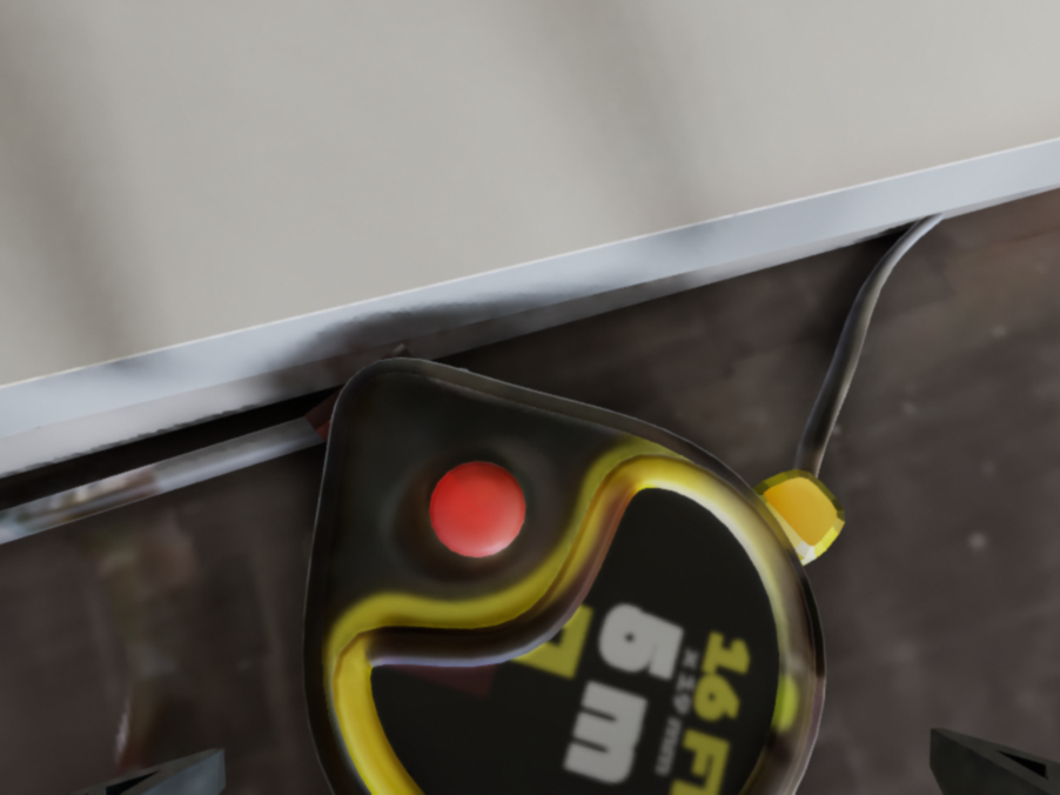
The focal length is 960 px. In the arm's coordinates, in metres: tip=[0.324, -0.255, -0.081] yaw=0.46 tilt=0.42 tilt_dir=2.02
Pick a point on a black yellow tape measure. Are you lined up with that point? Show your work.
Black yellow tape measure: pixel (614, 609)
Going straight down, the gripper lands at: (580, 751)
Error right in the picture: about 0.004 m
Error up in the picture: about 0.017 m
Picture right, in the arm's axes = (cos(yaw), sin(yaw)) = (cos(0.46), sin(0.46)) = (0.896, 0.444)
Picture up, in the arm's axes = (-sin(yaw), cos(yaw)) = (-0.444, 0.896)
Move = error right * picture right + error up * picture up = 0.004 * (0.896, 0.444) + 0.017 * (-0.444, 0.896) = (-0.004, 0.017) m
Goal = tip + move = (0.324, -0.255) + (-0.004, 0.017) = (0.320, -0.238) m
Length of the move = sqrt((-0.004)^2 + 0.017^2) = 0.017 m
Lined up (within 0.02 m)? 0.017 < 0.02, so yes
